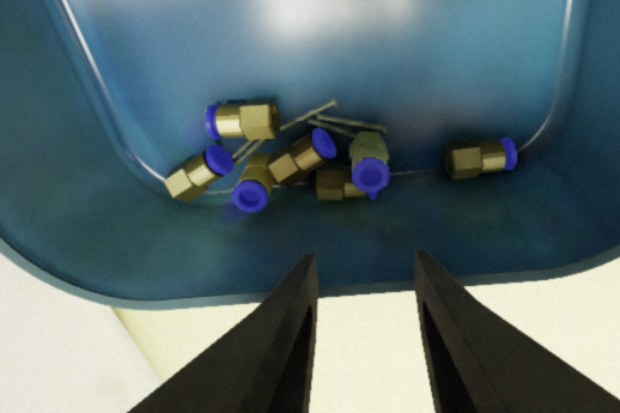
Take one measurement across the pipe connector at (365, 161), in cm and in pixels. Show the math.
True span ≈ 1.5 cm
Endpoints: (351, 163), (387, 160)
Span in the image = √((387 − 351)² + (163 − 160)²) = 36 px
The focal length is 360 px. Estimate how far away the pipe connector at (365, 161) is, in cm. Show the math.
Distance from the camera = focal length × true span / span in the image = 360 × 1.5 / 36 = 15.0 cm
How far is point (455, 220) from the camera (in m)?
0.156
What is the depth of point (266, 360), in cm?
6.0
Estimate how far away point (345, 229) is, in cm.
16.0
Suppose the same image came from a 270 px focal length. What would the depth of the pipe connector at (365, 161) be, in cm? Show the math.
Distance from the camera = focal length × true span / span in the image = 270 × 1.5 / 36 = 11.2 cm
